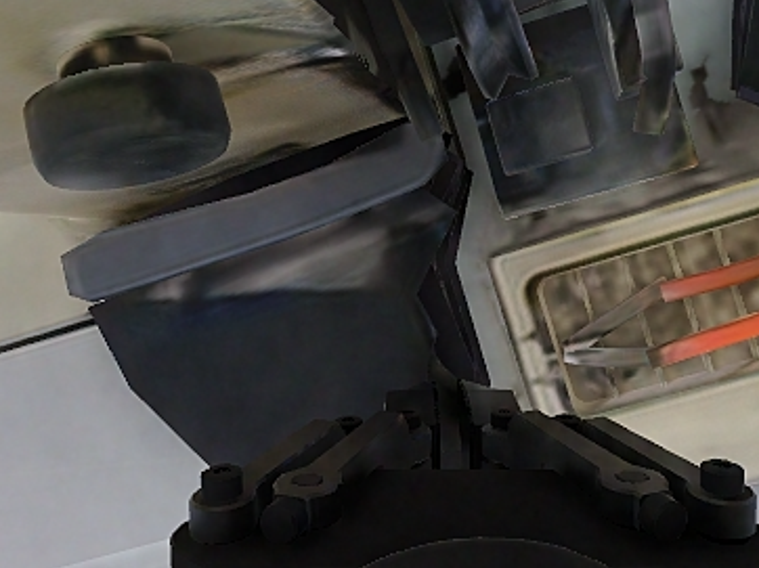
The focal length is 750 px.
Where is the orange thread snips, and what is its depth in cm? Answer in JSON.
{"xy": [667, 290], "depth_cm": 24.3}
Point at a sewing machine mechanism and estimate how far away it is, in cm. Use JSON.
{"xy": [611, 84], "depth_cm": 24.5}
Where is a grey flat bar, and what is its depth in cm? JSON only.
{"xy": [120, 248], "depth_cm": 22.8}
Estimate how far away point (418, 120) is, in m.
0.215
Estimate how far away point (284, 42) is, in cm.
15.7
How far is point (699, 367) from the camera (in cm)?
25.9
